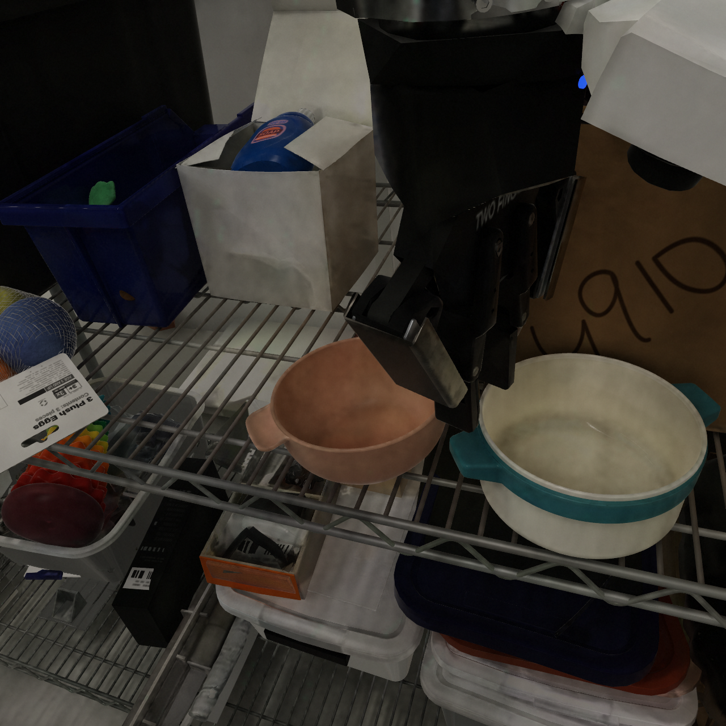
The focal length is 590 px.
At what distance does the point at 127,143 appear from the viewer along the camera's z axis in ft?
2.12

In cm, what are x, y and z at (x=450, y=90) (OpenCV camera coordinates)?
(2.5, -7.9, 17.0)

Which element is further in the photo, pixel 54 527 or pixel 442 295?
pixel 54 527

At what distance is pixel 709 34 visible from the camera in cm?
11.0

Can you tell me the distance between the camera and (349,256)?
575 mm

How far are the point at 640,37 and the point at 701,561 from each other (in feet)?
1.02

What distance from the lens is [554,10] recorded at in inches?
6.41

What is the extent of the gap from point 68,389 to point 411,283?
0.38 metres

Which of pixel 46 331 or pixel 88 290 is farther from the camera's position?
pixel 88 290

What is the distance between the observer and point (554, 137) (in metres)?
0.18

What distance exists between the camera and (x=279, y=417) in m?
0.40

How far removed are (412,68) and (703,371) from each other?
0.30 metres

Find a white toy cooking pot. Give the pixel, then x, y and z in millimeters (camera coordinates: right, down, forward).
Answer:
(588,429), at (158, 47, 409)

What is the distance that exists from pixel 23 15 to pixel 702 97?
0.61 m

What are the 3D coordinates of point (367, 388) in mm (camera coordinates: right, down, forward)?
(3, 19, 451)

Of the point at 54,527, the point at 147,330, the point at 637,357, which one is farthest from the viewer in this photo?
the point at 147,330

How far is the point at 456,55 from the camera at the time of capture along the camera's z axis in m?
0.16

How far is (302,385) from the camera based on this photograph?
432 millimetres
